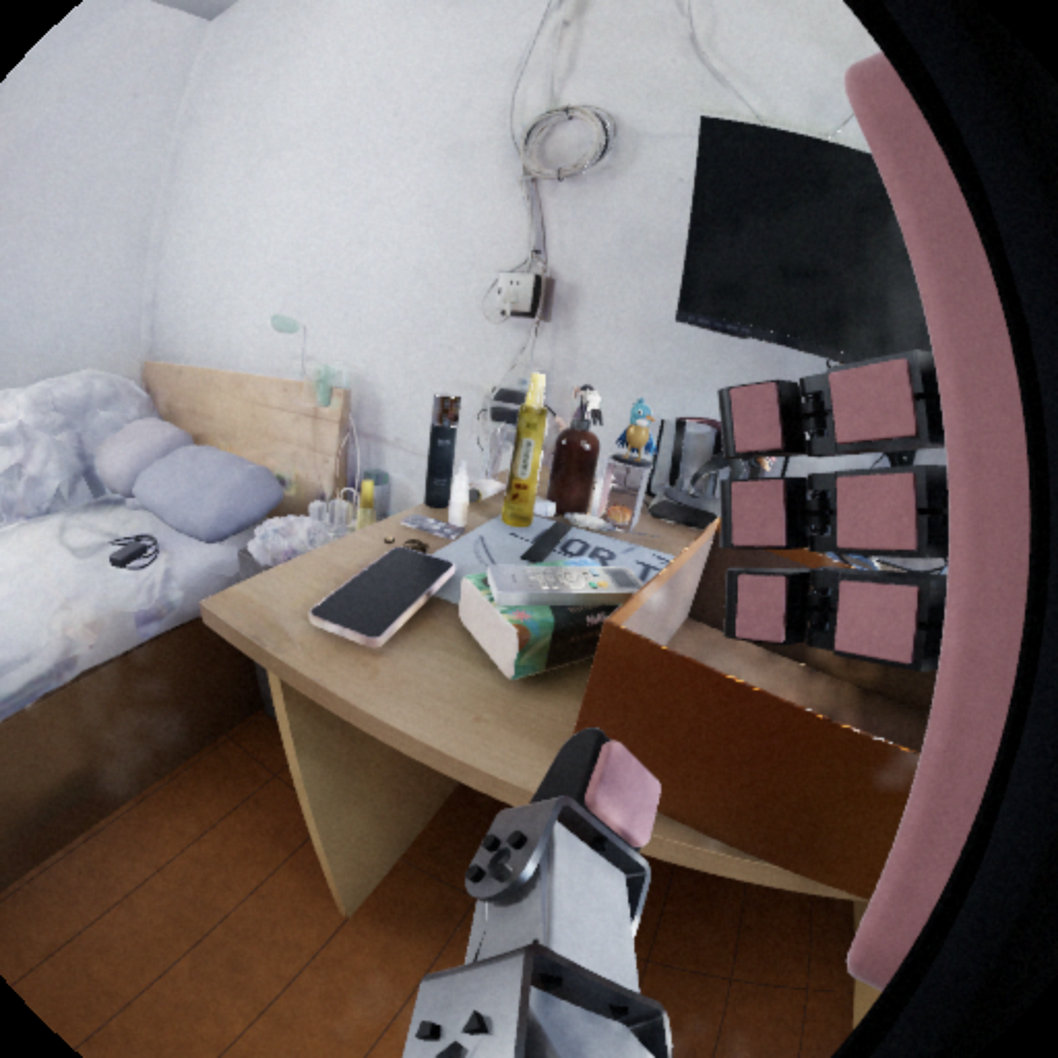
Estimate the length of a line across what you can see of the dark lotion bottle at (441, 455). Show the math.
Real size ~ 12.0 cm
Opposite edges: (436, 507), (444, 428)
Apparent size = sqrt((444 - 436)**2 + (507 - 428)**2) = 79 px
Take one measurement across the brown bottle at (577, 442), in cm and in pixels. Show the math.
Real size ~ 20.2 cm
Opposite edges: (566, 514), (586, 388)
Apparent size = sqrt((586 - 566)**2 + (514 - 388)**2) = 128 px
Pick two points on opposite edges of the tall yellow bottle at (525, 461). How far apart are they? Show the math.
Real size ~ 16.8 cm
Opposite edges: (515, 526), (535, 407)
Apparent size = sqrt((535 - 515)**2 + (526 - 407)**2) = 121 px
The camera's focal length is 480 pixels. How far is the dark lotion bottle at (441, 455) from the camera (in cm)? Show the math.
Distance from the camera = focal length * real size / apparent size = 480 * 12.0 / 79 = 72.9 cm
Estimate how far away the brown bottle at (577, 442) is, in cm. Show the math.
Distance from the camera = focal length * real size / apparent size = 480 * 20.2 / 128 = 75.8 cm
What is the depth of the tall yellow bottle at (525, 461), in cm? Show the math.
Distance from the camera = focal length * real size / apparent size = 480 * 16.8 / 121 = 66.6 cm
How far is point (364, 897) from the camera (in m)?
0.715
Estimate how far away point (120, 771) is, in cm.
70.0
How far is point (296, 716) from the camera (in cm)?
46.4
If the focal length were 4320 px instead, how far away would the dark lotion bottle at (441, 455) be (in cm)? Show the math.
Distance from the camera = focal length * real size / apparent size = 4320 * 12.0 / 79 = 656.2 cm
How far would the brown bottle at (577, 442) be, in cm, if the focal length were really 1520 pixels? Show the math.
Distance from the camera = focal length * real size / apparent size = 1520 * 20.2 / 128 = 239.9 cm
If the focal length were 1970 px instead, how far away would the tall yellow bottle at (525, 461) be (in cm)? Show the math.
Distance from the camera = focal length * real size / apparent size = 1970 * 16.8 / 121 = 273.5 cm
